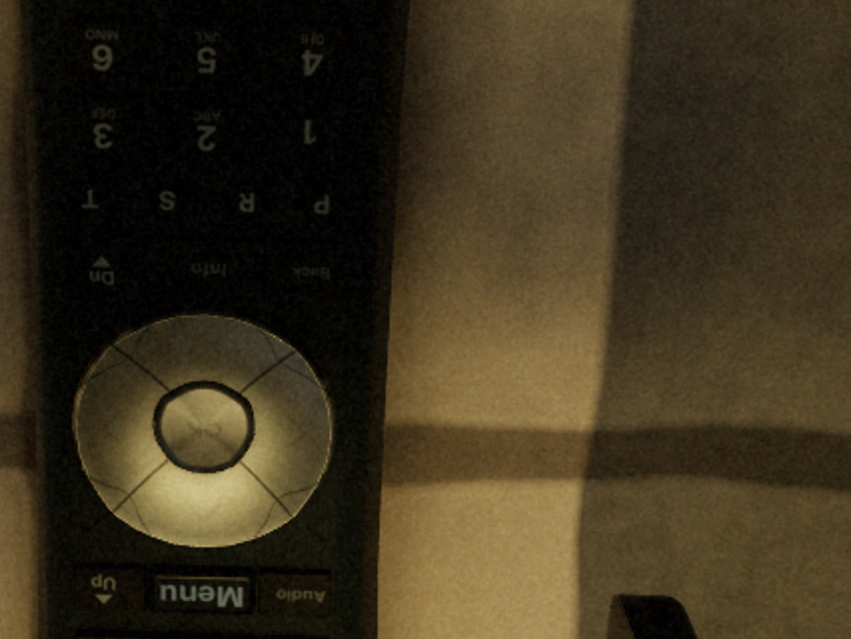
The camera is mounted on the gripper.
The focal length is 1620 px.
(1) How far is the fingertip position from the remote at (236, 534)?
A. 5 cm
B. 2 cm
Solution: A.
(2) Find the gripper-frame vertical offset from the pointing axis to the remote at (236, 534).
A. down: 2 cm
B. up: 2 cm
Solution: A.
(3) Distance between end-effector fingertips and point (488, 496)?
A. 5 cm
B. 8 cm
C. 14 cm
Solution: B.
